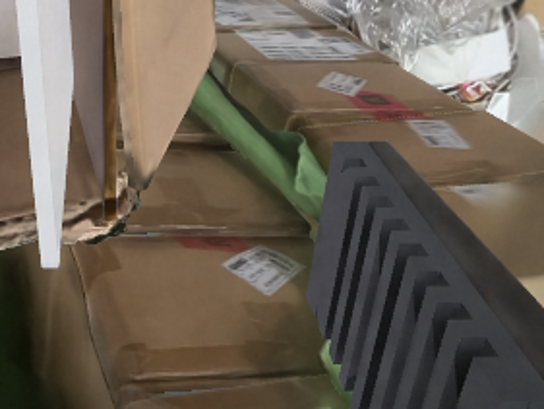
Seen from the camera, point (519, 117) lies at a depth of 66.1 inches.
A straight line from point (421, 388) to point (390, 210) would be 0.7 inches long.
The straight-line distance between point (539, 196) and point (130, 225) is 17.6 inches.
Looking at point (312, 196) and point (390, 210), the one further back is point (312, 196).
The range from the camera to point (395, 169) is 3.2 inches.
